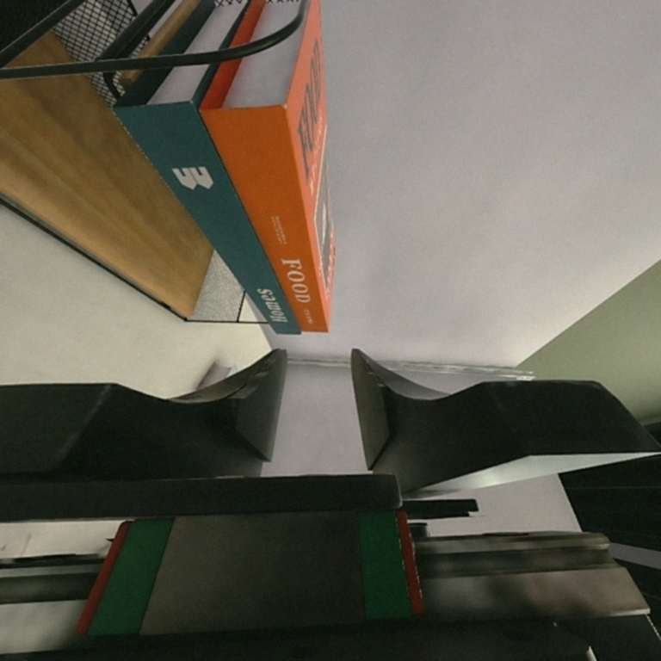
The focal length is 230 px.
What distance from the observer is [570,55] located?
279 millimetres

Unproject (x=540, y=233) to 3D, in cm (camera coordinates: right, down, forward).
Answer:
(42.4, -19.6, 45.9)

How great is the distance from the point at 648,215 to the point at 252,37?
0.689 metres

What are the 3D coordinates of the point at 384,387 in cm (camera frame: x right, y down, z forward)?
(2.0, 2.1, 8.3)

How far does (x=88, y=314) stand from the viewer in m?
0.248

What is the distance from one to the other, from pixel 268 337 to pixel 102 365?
0.599 metres

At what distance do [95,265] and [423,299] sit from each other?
649 mm

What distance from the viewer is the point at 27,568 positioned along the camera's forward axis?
25 millimetres

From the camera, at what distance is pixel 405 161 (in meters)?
0.379

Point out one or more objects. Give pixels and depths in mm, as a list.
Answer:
- orange book (283, 157): 121 mm
- dark teal book (202, 188): 138 mm
- black wire shelf (40, 103): 192 mm

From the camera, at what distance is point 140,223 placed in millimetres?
286

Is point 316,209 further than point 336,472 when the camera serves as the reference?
No

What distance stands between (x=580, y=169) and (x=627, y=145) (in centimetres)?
5.2

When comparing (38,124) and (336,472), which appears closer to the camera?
(38,124)

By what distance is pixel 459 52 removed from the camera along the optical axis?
0.932 feet

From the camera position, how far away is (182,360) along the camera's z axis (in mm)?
393

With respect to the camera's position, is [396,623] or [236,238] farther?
[236,238]

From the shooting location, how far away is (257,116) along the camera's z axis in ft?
0.344
